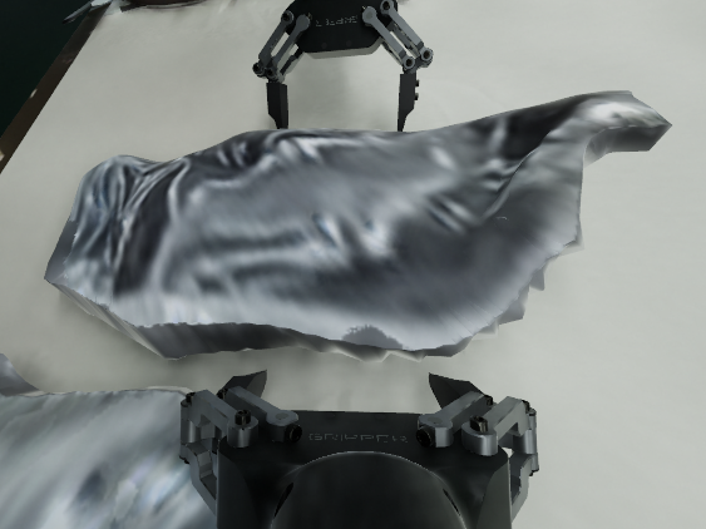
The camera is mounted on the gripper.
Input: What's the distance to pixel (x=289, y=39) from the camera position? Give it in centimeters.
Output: approximately 24 cm
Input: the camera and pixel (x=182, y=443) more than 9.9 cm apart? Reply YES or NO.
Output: YES
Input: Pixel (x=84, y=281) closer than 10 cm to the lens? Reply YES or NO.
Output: NO
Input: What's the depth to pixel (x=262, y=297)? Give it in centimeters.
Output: approximately 18 cm
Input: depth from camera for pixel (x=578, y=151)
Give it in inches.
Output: approximately 7 in
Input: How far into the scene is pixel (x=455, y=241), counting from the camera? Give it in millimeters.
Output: approximately 184 mm
